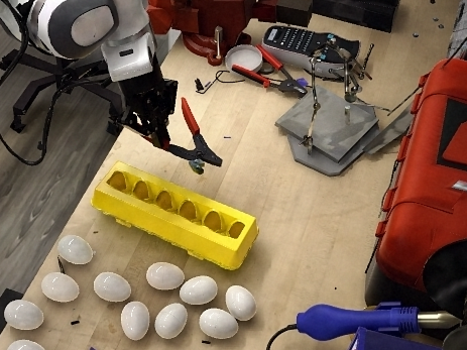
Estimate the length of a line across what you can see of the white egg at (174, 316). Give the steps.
Physical size: about 5.9 cm
Edges: (158, 333), (184, 307)
Size in pixels = sqrt((184 - 158)^2 + (333 - 307)^2) = 37 px
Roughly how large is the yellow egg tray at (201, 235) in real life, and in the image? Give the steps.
Physical size: about 28.7 cm
Edges: (98, 184), (250, 248)
Size in pixels = sqrt((250 - 98)^2 + (248 - 184)^2) = 165 px
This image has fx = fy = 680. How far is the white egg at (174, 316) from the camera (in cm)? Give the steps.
Distance = focal length * physical size / size in pixels = 680 * 5.9 / 37 = 108.4 cm
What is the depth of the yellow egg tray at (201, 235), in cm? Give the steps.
Distance = focal length * physical size / size in pixels = 680 * 28.7 / 165 = 118.3 cm
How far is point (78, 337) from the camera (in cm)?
109.3
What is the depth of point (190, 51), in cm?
151.7
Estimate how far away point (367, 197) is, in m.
1.282
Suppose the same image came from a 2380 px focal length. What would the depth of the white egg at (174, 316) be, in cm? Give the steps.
Distance = focal length * physical size / size in pixels = 2380 * 5.9 / 37 = 379.5 cm
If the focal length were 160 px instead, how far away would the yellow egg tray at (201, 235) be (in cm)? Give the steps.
Distance = focal length * physical size / size in pixels = 160 * 28.7 / 165 = 27.8 cm
